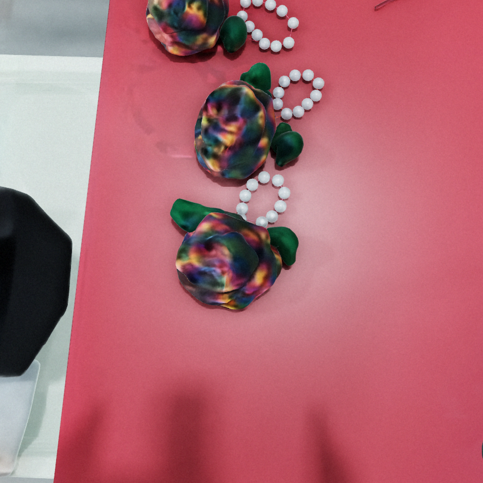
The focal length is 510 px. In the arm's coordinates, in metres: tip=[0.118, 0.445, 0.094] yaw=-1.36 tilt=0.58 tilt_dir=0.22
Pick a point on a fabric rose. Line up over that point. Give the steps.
Fabric rose: at (228, 139)
Going straight down, the gripper lands at: (238, 343)
Gap right in the image ~ -0.009 m
Gap up in the image ~ 0.106 m
Image right, in the arm's axes = (cos(yaw), sin(yaw)) = (cos(-1.36), sin(-1.36)) = (0.209, -0.978)
Image up, in the arm's axes = (-sin(yaw), cos(yaw)) = (0.978, 0.209)
Move = gap right * image right + gap up * image up = -0.009 * (0.209, -0.978) + 0.106 * (0.978, 0.209) = (0.102, 0.031) m
Goal = tip + move = (0.118, 0.445) + (0.102, 0.031) = (0.220, 0.476) m
Length of the move = sqrt(0.102**2 + 0.031**2) = 0.107 m
Lined up before the move (within 0.02 m)? 0.107 >= 0.02, so no
